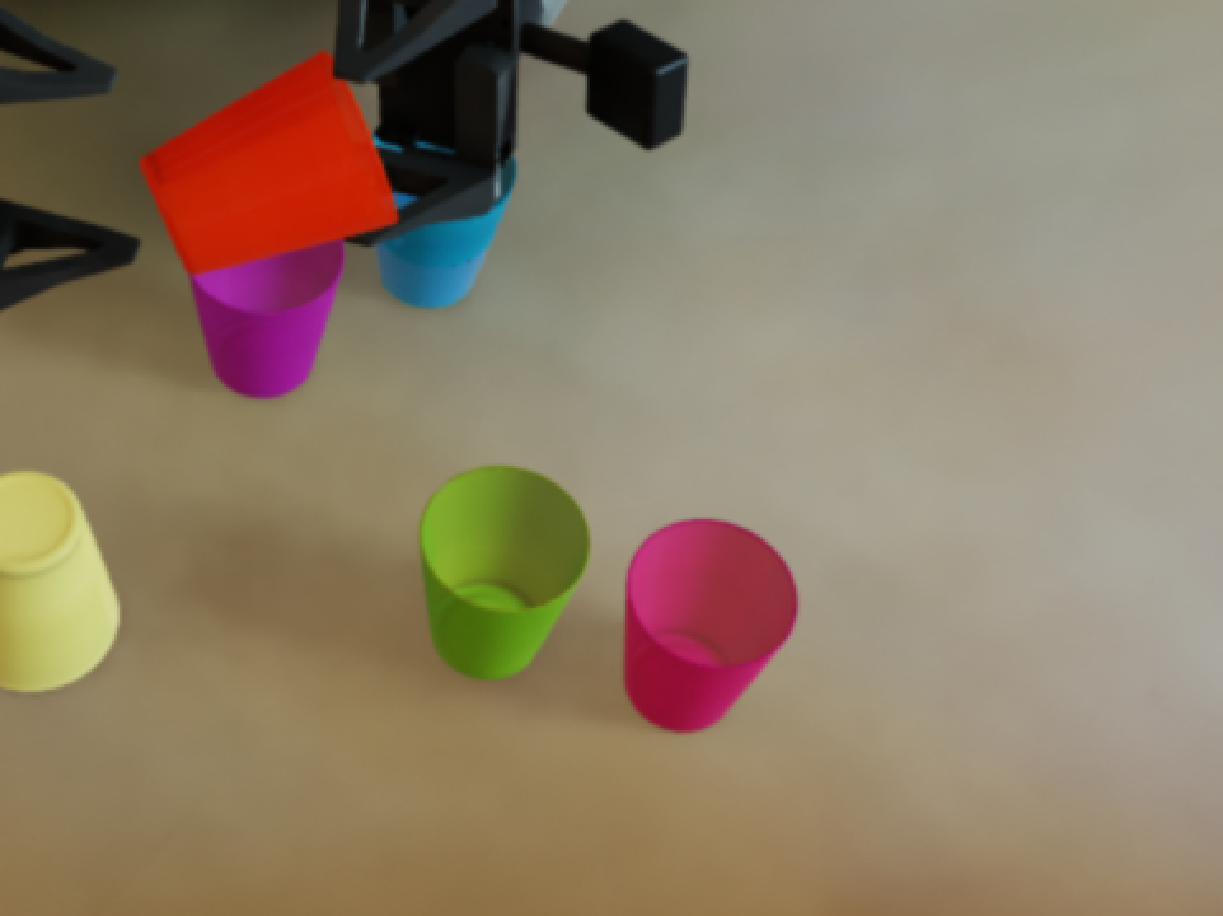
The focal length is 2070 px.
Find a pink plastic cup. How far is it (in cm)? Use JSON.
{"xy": [697, 601], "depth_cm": 98.0}
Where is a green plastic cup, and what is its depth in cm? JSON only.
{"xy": [474, 543], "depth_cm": 97.9}
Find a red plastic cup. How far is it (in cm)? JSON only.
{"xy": [252, 169], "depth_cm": 81.8}
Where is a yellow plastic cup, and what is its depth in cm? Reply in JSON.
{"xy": [19, 563], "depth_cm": 88.3}
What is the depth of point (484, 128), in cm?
90.1
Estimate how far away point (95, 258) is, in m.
0.859
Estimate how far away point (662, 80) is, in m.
0.866
